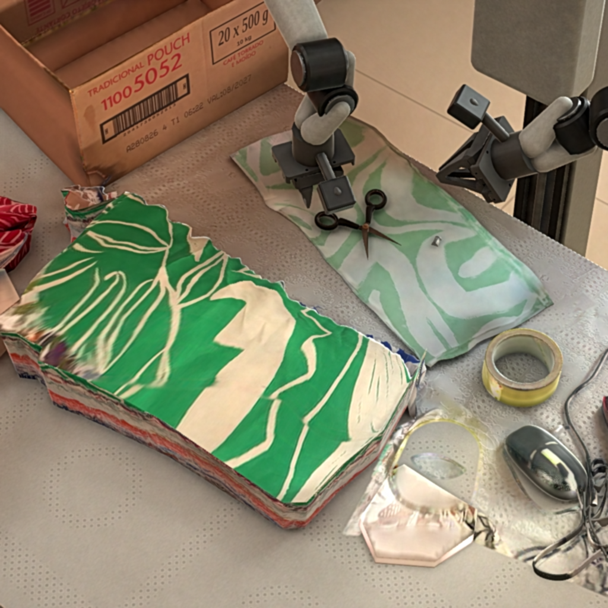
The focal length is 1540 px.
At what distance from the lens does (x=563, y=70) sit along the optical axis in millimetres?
2123

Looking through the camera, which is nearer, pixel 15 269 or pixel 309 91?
pixel 309 91

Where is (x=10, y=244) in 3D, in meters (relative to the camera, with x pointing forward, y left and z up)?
(2.162, 0.413, 0.083)

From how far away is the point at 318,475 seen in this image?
1.881 meters

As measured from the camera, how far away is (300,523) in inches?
75.06

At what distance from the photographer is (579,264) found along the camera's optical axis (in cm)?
217.6

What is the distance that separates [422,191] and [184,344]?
0.499 meters

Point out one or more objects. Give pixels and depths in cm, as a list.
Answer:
- black computer mouse (560, 474): 192.7 cm
- black handled scissors (376, 192): 226.2 cm
- yellow tape roll (540, 392): 200.2 cm
- black cable (591, 482): 194.0 cm

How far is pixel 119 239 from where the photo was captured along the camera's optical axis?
2.055 m

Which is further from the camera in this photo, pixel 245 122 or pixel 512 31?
pixel 245 122

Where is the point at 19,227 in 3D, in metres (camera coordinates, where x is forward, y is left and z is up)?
(2.188, 0.404, 0.109)

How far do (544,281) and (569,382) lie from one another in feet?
0.583

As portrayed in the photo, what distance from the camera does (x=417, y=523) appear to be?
190.8cm

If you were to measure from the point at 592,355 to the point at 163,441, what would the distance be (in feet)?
1.934

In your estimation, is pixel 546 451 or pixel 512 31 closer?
pixel 546 451

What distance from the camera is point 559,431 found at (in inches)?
78.63

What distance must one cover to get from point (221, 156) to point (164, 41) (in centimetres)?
22.3

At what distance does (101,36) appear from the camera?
2.480 metres
